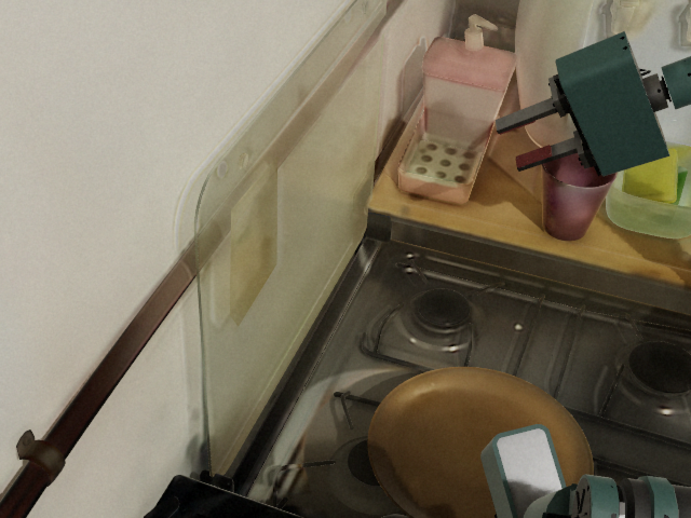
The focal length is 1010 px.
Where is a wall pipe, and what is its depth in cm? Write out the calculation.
Position in the image: (89, 396)
Endpoints: (116, 340), (138, 356)
Apparent size = √((138 − 116)² + (356 − 340)²) = 27 px
Actual size ≈ 2.1 cm
Depth = focal length × actual size / apparent size = 1010 × 2.1 / 27 = 78.6 cm
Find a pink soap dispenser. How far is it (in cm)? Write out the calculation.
Position in the image: (428, 155)
Endpoints: (434, 198), (464, 82)
Apparent size = √((464 − 434)² + (198 − 82)²) = 120 px
Actual size ≈ 16.8 cm
Depth = focal length × actual size / apparent size = 1010 × 16.8 / 120 = 141.4 cm
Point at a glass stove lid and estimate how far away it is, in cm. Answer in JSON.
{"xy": [261, 256], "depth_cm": 99.1}
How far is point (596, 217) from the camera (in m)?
1.378
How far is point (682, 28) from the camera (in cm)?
137.7
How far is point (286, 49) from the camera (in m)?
0.988
